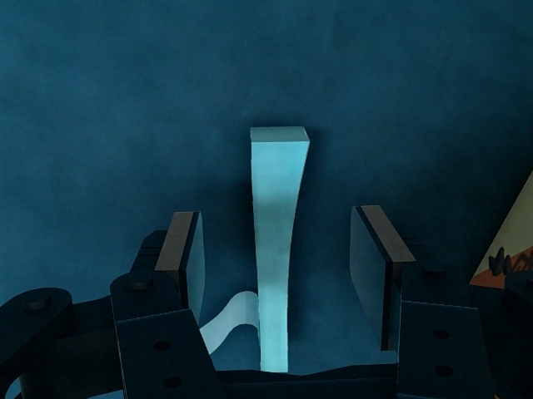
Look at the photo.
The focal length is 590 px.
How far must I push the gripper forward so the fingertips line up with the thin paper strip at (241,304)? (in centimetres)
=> Approx. 2.6 centimetres.
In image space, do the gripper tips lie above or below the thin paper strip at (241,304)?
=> In the picture, the gripper tips are above the thin paper strip at (241,304).
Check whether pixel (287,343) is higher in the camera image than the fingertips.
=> No.
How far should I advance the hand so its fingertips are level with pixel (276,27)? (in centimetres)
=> 3.6 centimetres in the pointing direction.
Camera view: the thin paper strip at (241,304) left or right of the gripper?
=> My answer: left.
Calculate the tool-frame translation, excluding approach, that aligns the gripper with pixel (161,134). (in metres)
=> Go 0.034 metres left and 0.023 metres up.
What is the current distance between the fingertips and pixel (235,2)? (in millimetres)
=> The gap is 72 millimetres.
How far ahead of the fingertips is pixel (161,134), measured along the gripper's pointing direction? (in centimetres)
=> It's 3.5 centimetres.
